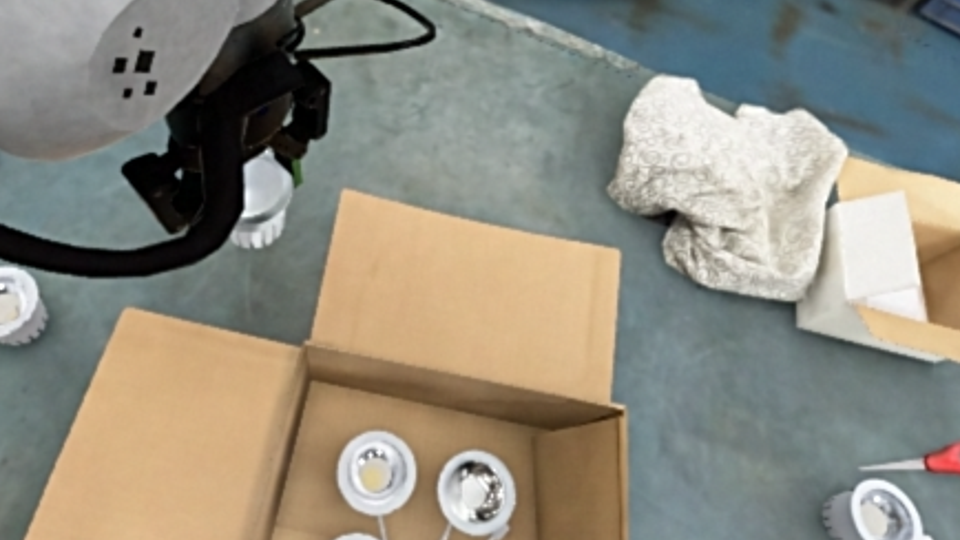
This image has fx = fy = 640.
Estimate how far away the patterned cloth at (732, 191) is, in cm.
68.8
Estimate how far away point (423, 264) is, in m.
0.518
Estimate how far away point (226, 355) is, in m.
0.483
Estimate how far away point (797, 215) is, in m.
0.728
